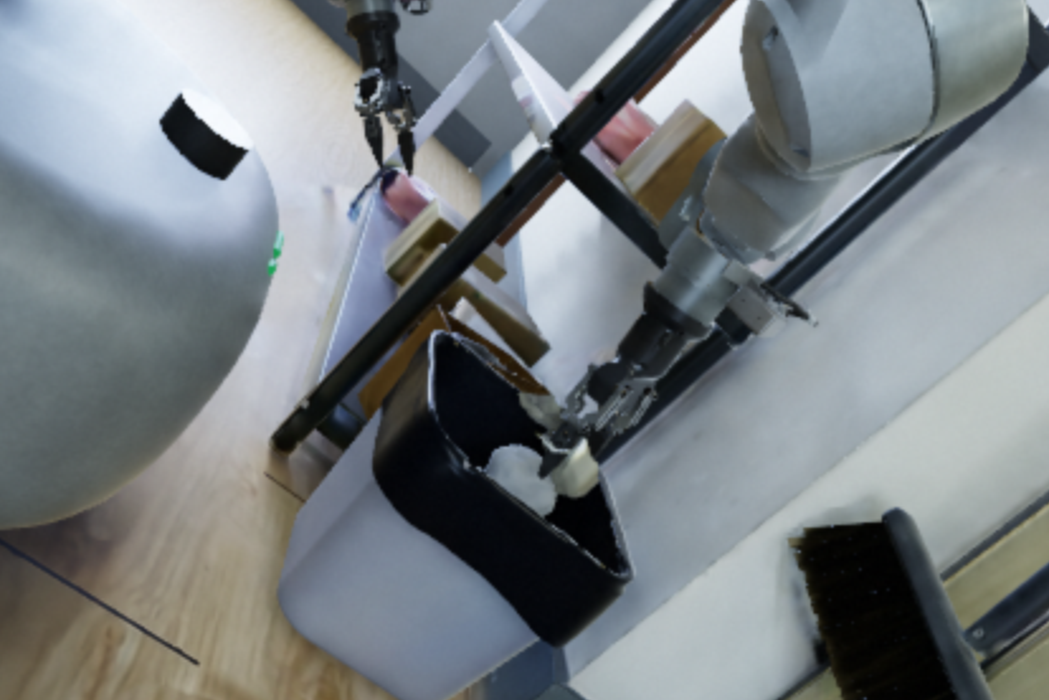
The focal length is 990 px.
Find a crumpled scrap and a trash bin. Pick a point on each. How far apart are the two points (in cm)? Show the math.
Crumpled scrap: at (520, 480), depth ≈ 89.6 cm
Trash bin: at (411, 620), depth ≈ 85.2 cm
Difference in the image plane ≈ 15.3 cm
Depth difference = 89.6 − 85.2 = 4.4 cm
Straight-line distance = √(difference in the image plane² + depth difference²) = √(15.3² + 4.4²) = 15.9 cm
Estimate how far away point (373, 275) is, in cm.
145.6
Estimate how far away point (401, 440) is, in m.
0.787
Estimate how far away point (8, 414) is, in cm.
53.8
